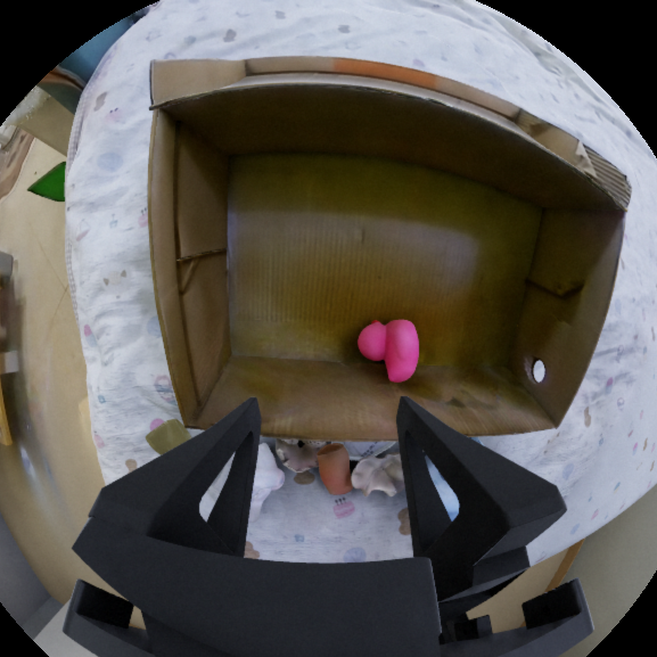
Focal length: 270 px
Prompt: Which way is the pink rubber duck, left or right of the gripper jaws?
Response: right

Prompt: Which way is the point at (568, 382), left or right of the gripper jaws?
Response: right

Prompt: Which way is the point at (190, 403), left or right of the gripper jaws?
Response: left

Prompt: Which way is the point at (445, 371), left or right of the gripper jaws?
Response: right

